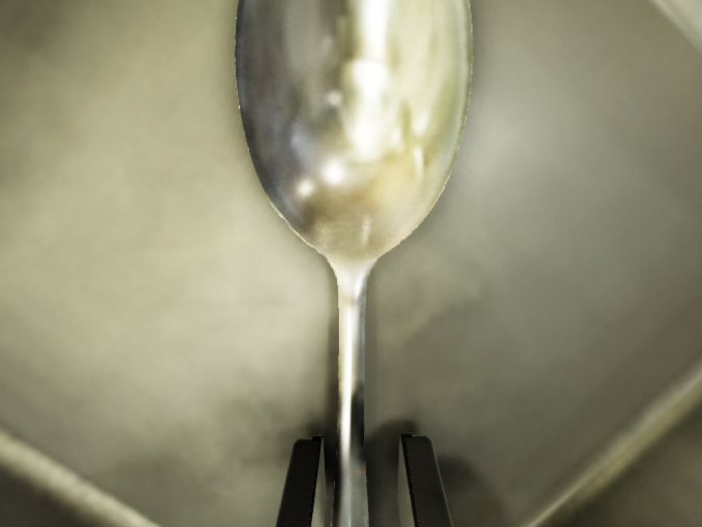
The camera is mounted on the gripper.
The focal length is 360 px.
Looking at the silver spoon located at (362, 37) and the point at (391, 472), the camera sits closer to the silver spoon located at (362, 37).
The camera is separated from the point at (359, 55) by 7 cm.
From the point at (612, 303) to the silver spoon located at (362, 37) it is 8 cm.
In this image, the depth of the point at (612, 303) is roughly 8 cm.
The camera depth at the point at (180, 48) is 7 cm.
